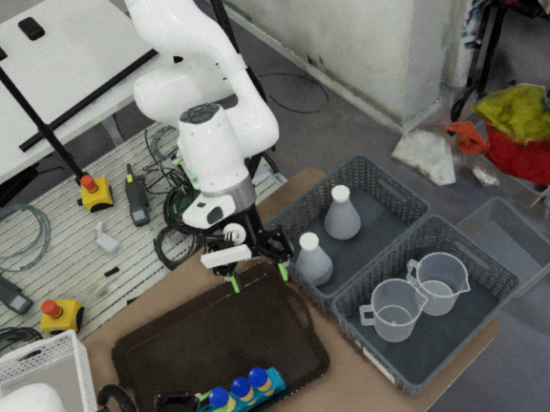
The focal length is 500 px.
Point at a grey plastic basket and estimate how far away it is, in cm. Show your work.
Location: (416, 364)
Edge pixels: (366, 355), (477, 244)
Size in the image = √((477 - 366)² + (355 - 244)²) = 157 px
True size ≈ 31.1 cm
Distance from the camera = focal length × true size / size in the image = 500 × 31.1 / 157 = 99.0 cm
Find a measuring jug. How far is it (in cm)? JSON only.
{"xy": [396, 321], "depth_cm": 104.1}
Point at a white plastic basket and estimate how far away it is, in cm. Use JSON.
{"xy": [82, 395], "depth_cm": 95.9}
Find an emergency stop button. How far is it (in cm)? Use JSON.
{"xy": [63, 318], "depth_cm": 122.2}
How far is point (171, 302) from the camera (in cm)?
112.9
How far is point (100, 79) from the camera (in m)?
1.582
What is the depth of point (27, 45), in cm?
172.6
